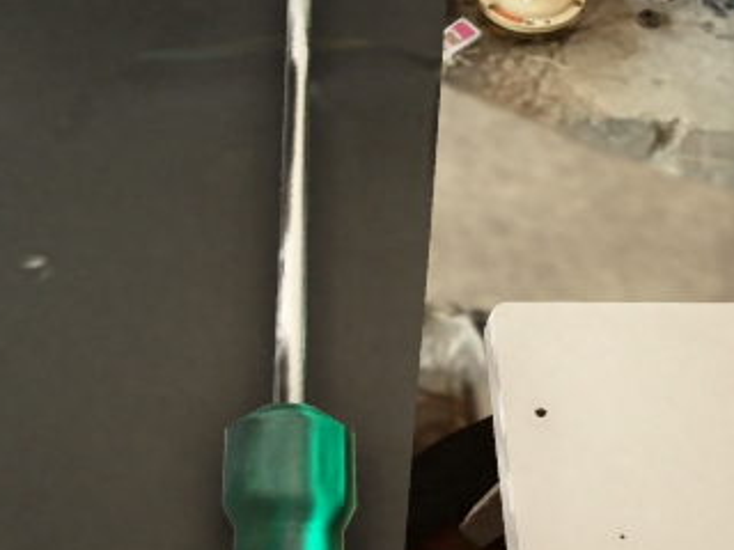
**Estimate how far from the lens the long green screwdriver @ <310, 473> is.
A) 19.0 cm
B) 5.7 cm
C) 8.5 cm
D) 12.7 cm**
C

**How far into the scene is the cream round cover @ <544, 3>, counting from the camera?
A) 55.4 cm
B) 114.9 cm
C) 26.7 cm**
B

**Find the depth of the spot at pixel <402, 207>.
A) 19.5 cm
B) 29.9 cm
C) 12.7 cm
D) 8.3 cm**
C

**What's the depth of the spot at pixel <698, 537> in this frame?
A) 58.0 cm
B) 29.2 cm**
B

**Please tell me the depth of the spot at pixel <26, 166> as seen from the camera.
A) 22.9 cm
B) 12.7 cm
C) 7.1 cm**
B

**What is the direct line distance between the cream round cover @ <544, 3> and the long green screwdriver @ <310, 473>?
A) 119.6 cm
B) 736.7 cm
C) 401.9 cm
D) 219.2 cm**
A

**Figure out whether the spot at pixel <508, 516> or the spot at pixel <512, 26> is nearer the camera.
A) the spot at pixel <512, 26>
B) the spot at pixel <508, 516>**
B

